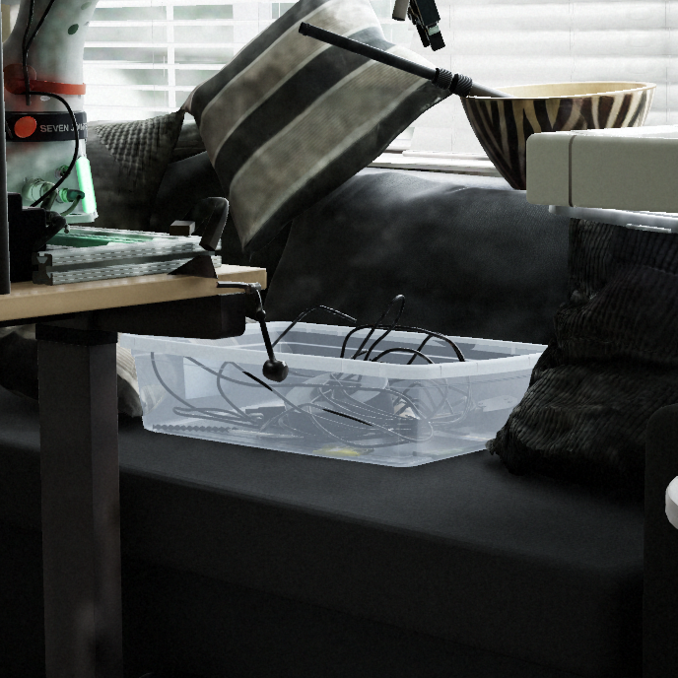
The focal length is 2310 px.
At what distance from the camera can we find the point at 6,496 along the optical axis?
3.370 metres

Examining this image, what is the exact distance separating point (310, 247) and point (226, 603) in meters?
0.899

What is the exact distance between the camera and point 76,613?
313.1 cm

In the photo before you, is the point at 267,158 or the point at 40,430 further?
the point at 267,158

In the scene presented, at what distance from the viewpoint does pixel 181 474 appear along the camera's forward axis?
10.215ft

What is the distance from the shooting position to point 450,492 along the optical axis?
297.8 cm

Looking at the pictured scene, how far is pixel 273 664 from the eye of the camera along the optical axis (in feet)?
10.007

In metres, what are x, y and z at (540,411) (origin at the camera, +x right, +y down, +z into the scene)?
(0.266, 0.096, 3.053)

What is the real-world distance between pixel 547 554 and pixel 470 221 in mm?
999

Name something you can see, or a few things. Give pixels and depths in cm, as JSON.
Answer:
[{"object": "black cables", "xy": [373, 345], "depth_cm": 338.2}, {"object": "black rod", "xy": [440, 79], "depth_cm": 357.9}]

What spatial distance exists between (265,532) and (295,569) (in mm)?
68

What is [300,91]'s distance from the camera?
12.539 ft

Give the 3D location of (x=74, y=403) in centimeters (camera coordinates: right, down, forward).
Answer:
(-35.3, 8.6, 308.9)

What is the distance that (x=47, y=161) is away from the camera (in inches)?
117.44

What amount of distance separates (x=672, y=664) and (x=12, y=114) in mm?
1124

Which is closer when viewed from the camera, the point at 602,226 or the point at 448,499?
the point at 448,499

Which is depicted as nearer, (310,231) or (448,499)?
(448,499)

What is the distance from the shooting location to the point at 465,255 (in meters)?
3.500
